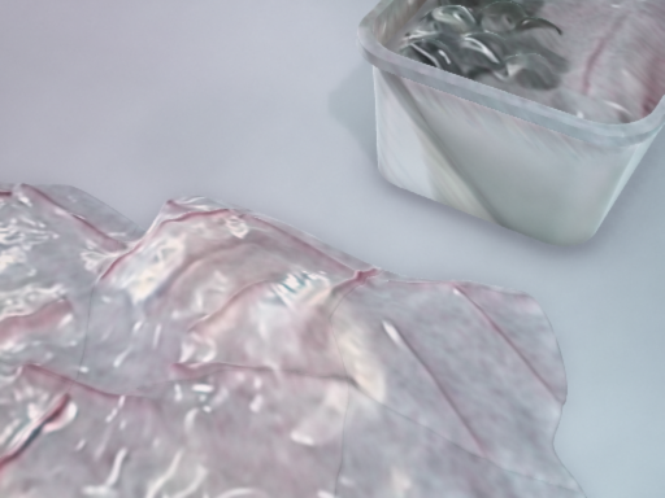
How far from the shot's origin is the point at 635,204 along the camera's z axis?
0.57 metres

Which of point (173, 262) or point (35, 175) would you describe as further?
point (35, 175)

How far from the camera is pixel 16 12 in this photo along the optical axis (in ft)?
2.19

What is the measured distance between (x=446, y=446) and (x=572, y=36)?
0.19 meters

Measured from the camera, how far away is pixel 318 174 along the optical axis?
58.1 centimetres

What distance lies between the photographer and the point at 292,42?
2.144ft

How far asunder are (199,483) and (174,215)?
145 mm

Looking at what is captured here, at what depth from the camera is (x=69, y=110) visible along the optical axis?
2.000 feet

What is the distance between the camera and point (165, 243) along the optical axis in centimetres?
52.5

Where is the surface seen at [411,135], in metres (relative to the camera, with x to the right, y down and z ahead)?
(0.033, -0.047, 0.543)

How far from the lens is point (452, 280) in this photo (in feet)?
1.74

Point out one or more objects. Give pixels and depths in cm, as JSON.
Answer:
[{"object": "rectangular clear plastic container", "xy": [451, 161], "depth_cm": 54.2}]

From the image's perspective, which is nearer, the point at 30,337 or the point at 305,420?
the point at 305,420

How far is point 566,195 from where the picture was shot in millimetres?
521

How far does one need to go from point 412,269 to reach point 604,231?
8.7 centimetres

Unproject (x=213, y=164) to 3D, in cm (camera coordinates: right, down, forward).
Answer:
(-5.3, -3.8, 58.4)

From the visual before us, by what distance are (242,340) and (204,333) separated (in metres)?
0.01

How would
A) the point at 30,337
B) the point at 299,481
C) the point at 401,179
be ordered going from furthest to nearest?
the point at 401,179
the point at 30,337
the point at 299,481
